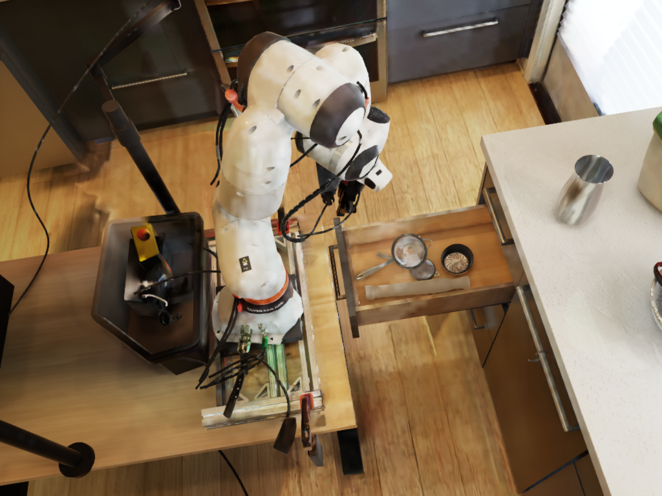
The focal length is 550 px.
**Verify: the metal utensil at x=415, y=257 has smaller depth from the camera than the drawer at x=458, y=51.**
yep

**i need the depth for the spot at pixel x=216, y=42
Give it in feet. No need to be exact.**
7 ft

**From the camera's point of view, is the spot at pixel x=582, y=234 more than 2.5 ft away?**
yep

**What margin of depth does the spot at pixel x=428, y=129 have over the steel tumbler at x=586, y=185? Give it in feet. No need to be exact.**
5 ft

**Which is the closer of the two, the spot at pixel x=408, y=357 or the spot at pixel x=508, y=82?**
the spot at pixel x=408, y=357

